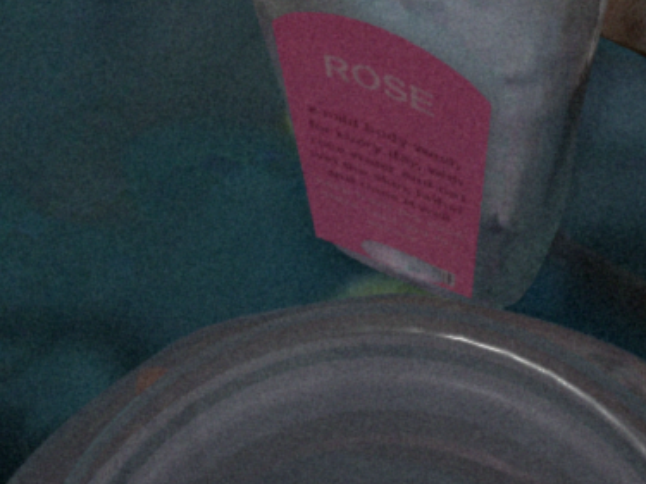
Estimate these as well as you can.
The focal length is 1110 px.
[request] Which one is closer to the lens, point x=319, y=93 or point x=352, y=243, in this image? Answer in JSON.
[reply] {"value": "point x=319, y=93"}
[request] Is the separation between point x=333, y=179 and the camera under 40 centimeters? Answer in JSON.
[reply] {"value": true}
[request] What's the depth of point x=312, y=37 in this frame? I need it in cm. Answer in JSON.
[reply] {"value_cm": 25.0}
